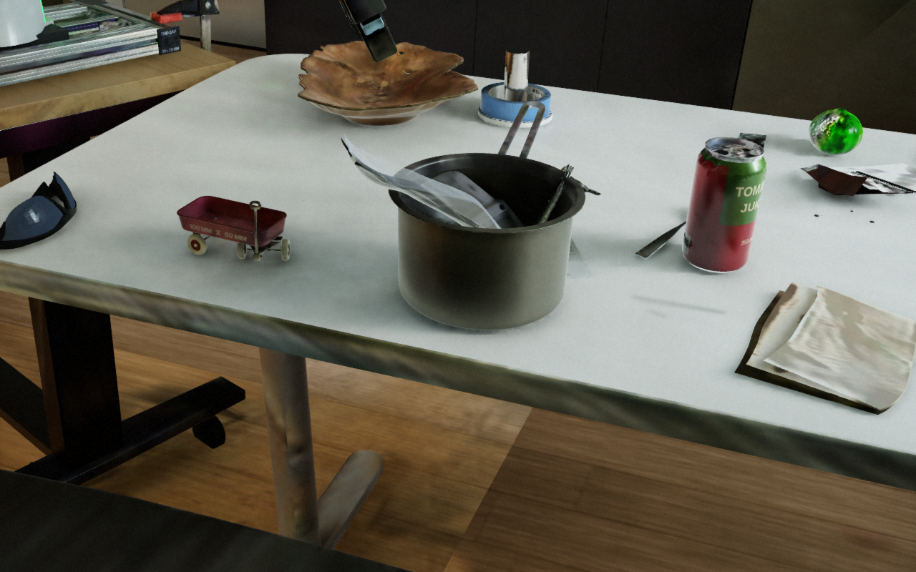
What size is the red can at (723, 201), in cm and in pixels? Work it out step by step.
Physical span ≈ 13.3 cm
Endpoints: (710, 271), (736, 138)
Span in pixels = √((736 − 710)² + (271 − 138)²) = 136 px
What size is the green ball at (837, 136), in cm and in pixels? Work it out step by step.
Physical span ≈ 6.0 cm
Endpoints: (825, 111), (846, 153)
Span in pixels = √((846 − 825)² + (153 − 111)²) = 47 px
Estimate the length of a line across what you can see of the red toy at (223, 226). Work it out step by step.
Physical span ≈ 9.9 cm
Endpoints: (180, 222), (281, 233)
Span in pixels = √((281 − 180)² + (233 − 222)²) = 102 px
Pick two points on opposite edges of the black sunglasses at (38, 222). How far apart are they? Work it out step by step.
Physical span ≈ 4.2 cm
Endpoints: (21, 203), (50, 235)
Span in pixels = √((50 − 21)² + (235 − 203)²) = 43 px
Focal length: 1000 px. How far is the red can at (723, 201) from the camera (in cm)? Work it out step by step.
Distance from the camera = focal length × physical span ÷ span in pixels = 1000 × 13.3 ÷ 136 = 97.8 cm
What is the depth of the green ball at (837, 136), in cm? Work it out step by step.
Distance from the camera = focal length × physical span ÷ span in pixels = 1000 × 6.0 ÷ 47 = 127.7 cm
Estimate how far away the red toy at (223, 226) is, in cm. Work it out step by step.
Distance from the camera = focal length × physical span ÷ span in pixels = 1000 × 9.9 ÷ 102 = 97.1 cm
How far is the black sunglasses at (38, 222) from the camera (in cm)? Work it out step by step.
Distance from the camera = focal length × physical span ÷ span in pixels = 1000 × 4.2 ÷ 43 = 97.7 cm
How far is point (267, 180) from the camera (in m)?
1.142
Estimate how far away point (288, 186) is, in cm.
112.9
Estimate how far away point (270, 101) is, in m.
1.384
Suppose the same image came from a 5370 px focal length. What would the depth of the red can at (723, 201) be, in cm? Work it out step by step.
Distance from the camera = focal length × physical span ÷ span in pixels = 5370 × 13.3 ÷ 136 = 525.2 cm
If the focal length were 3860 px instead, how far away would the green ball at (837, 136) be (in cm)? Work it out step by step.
Distance from the camera = focal length × physical span ÷ span in pixels = 3860 × 6.0 ÷ 47 = 492.8 cm
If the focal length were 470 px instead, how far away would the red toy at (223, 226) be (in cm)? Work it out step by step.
Distance from the camera = focal length × physical span ÷ span in pixels = 470 × 9.9 ÷ 102 = 45.6 cm
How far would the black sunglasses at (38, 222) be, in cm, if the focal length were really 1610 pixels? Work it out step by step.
Distance from the camera = focal length × physical span ÷ span in pixels = 1610 × 4.2 ÷ 43 = 157.3 cm
